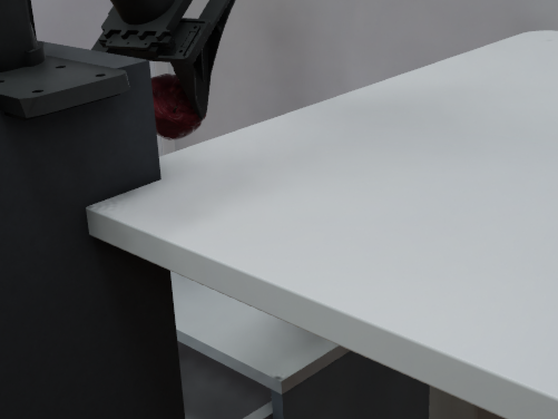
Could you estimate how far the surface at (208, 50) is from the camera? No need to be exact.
In camera coordinates, the surface at (208, 50) has a depth of 81 centimetres.

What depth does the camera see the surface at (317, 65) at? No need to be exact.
From the look of it, the surface at (317, 65) is 117 centimetres from the camera.

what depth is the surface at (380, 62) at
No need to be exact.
Along the camera's viewing axis, the surface at (380, 62) is 110 centimetres out.

